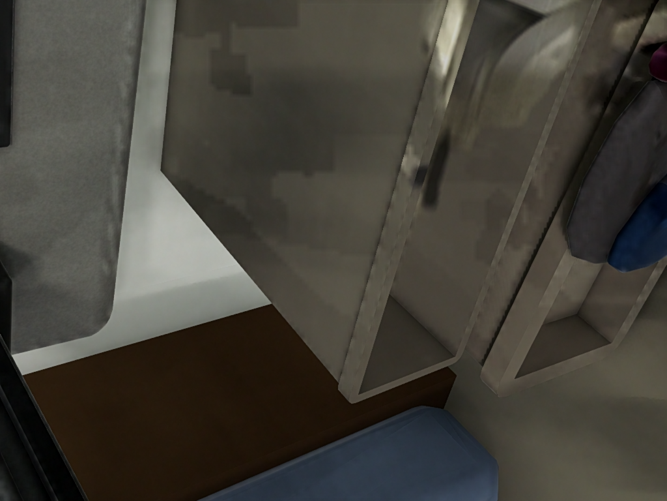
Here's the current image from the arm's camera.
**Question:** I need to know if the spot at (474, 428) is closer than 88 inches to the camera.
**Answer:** Yep

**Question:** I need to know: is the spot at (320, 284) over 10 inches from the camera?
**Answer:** Yep

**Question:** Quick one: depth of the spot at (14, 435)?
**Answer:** Along the camera's viewing axis, the spot at (14, 435) is 23.8 inches out.

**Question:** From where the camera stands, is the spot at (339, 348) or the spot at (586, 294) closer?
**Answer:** Of the spot at (339, 348) and the spot at (586, 294), the shallower in depth is the spot at (339, 348).

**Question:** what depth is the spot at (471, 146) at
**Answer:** The distance between the lens and the spot at (471, 146) is 32.9 inches.

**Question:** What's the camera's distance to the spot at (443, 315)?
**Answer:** Along the camera's viewing axis, the spot at (443, 315) is 36.5 inches out.

